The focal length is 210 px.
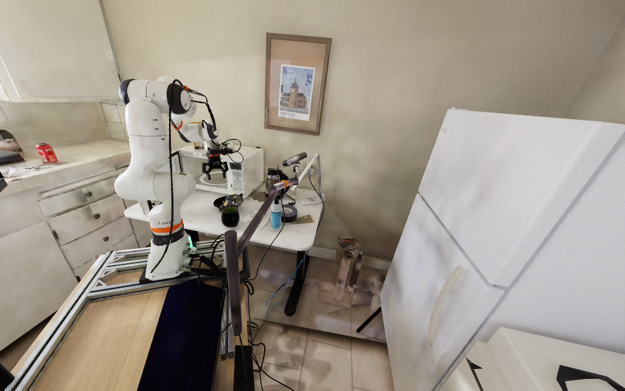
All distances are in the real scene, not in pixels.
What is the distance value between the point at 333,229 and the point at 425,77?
1.402m

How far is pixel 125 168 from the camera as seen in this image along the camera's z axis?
159.3 centimetres

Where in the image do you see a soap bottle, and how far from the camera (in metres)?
[274,219], 1.214 metres

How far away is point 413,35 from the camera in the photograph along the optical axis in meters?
1.311

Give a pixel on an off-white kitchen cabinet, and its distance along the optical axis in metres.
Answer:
[98,217], 1.473 metres

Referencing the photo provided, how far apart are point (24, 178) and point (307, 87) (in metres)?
1.720

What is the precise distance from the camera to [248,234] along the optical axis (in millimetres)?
644

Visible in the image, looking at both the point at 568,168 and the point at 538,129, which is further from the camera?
the point at 538,129

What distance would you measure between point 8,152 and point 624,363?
9.736ft

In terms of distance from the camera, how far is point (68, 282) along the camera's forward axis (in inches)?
54.82

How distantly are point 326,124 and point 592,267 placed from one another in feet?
4.767

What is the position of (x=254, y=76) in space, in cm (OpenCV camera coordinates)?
(-43.5, -90.0, 155.0)

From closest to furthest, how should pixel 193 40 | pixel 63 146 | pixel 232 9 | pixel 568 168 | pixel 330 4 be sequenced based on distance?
1. pixel 568 168
2. pixel 330 4
3. pixel 232 9
4. pixel 193 40
5. pixel 63 146

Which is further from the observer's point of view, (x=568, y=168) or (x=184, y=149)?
(x=184, y=149)

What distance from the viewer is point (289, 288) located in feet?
5.853

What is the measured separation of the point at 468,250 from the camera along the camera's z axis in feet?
2.475

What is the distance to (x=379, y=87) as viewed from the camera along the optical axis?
57.36 inches

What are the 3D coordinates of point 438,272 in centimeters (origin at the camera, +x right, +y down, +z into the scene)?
(56.4, 34.5, 91.9)

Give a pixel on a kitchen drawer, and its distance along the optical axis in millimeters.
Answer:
(108,186), 1522 millimeters

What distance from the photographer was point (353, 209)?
1888 millimetres
